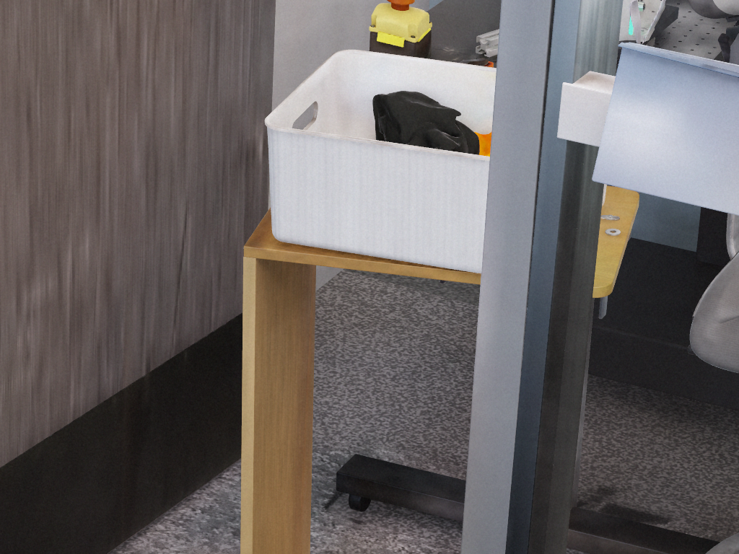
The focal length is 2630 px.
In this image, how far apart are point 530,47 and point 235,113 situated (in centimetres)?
141.1

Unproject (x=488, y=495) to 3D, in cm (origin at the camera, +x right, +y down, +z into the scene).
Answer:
(12.0, 22.1, 264.7)

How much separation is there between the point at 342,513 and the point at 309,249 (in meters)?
0.82

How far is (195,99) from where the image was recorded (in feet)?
12.12

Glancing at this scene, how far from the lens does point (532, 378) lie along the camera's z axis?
8.425ft

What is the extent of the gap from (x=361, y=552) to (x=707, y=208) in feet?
5.37

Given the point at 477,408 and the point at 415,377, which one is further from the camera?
the point at 415,377

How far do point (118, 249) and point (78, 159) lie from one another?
0.19 meters

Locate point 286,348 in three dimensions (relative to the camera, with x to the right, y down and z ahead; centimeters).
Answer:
(-11.1, 9.6, 349.5)

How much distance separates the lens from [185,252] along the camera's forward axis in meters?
3.78

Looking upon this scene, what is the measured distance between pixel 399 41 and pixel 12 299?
635 millimetres

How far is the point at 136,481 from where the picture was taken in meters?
3.84

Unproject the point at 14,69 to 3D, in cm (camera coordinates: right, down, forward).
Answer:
(-44.7, -26.2, 331.2)

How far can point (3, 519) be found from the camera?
356.6 centimetres

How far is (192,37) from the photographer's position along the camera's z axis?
3.65 m

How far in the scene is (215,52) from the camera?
145.92 inches

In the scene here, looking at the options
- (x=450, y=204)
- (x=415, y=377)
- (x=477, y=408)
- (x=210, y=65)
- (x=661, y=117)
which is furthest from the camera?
(x=415, y=377)

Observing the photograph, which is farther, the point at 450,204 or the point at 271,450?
the point at 271,450

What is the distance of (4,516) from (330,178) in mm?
732

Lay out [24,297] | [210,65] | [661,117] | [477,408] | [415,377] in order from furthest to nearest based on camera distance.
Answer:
[415,377] → [210,65] → [24,297] → [477,408] → [661,117]

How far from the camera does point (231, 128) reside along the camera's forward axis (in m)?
3.80

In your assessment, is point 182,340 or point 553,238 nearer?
point 553,238

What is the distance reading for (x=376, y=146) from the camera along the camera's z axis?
3.16m
